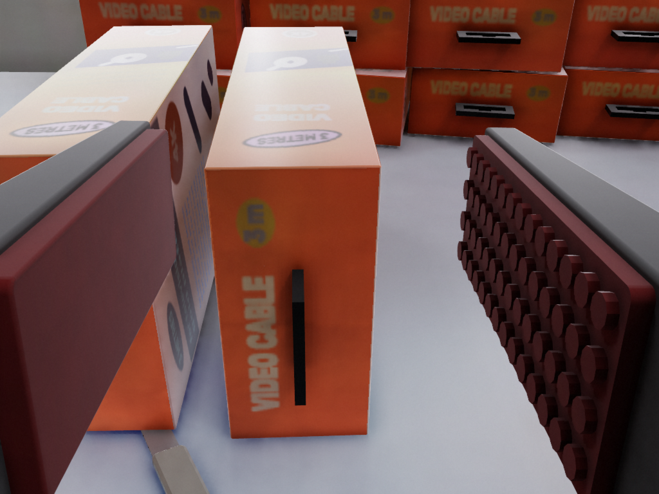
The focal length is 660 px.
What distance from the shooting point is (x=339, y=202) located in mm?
177

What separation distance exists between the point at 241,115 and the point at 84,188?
13.7 centimetres

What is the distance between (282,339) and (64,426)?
0.460ft

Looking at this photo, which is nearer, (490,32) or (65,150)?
(65,150)

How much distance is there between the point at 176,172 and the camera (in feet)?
0.745

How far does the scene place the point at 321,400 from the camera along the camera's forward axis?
21.4 centimetres

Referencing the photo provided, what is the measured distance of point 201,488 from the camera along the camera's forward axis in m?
0.197

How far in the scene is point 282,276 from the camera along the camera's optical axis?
18.9 centimetres

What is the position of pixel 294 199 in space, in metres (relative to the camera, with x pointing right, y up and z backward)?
(-0.009, 0.013, -0.176)

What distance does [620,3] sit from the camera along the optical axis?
0.410 meters

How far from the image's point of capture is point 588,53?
0.427m

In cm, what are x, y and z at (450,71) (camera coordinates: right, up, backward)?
(7.8, 11.3, -42.9)

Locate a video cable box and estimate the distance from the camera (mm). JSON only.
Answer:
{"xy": [301, 135], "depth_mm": 190}

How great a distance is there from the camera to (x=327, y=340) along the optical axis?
7.92 inches

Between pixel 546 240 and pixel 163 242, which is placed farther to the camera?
pixel 163 242

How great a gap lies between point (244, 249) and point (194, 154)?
89mm

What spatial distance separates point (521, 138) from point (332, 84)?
14.5 centimetres

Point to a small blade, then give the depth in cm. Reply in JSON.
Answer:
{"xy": [170, 475], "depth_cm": 20.1}

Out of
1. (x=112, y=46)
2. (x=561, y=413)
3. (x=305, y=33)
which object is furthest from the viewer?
(x=305, y=33)
